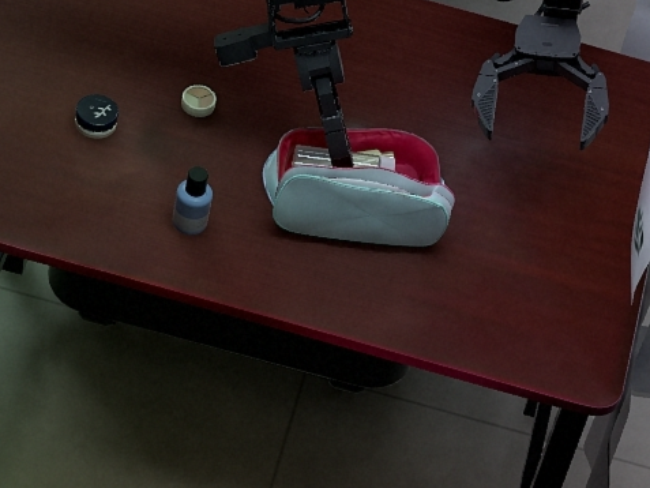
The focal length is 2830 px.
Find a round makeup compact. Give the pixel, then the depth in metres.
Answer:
[199,102], 3.728 metres

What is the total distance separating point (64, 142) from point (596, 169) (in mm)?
711

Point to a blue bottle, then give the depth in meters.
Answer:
(190, 221), 3.578 meters

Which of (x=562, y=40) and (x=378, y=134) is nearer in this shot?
(x=562, y=40)

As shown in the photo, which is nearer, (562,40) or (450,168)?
(562,40)

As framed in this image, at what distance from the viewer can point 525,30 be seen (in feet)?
11.420

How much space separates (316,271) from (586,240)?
0.370m

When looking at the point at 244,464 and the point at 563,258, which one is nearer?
the point at 563,258

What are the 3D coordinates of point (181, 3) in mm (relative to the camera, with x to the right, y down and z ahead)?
(-196, -329, 3865)

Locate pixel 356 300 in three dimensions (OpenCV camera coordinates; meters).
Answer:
(0.040, 0.071, 3.573)

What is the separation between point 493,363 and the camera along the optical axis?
354.2cm

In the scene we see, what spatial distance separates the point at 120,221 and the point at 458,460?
97.0cm

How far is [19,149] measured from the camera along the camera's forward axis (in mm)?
3649

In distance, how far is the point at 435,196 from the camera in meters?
3.545

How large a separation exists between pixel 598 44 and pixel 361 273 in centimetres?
152.3

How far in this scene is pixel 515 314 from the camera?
359.9cm

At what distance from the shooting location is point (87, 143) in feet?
12.052

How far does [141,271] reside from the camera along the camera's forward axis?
3.549 meters

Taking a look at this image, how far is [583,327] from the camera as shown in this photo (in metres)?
3.602
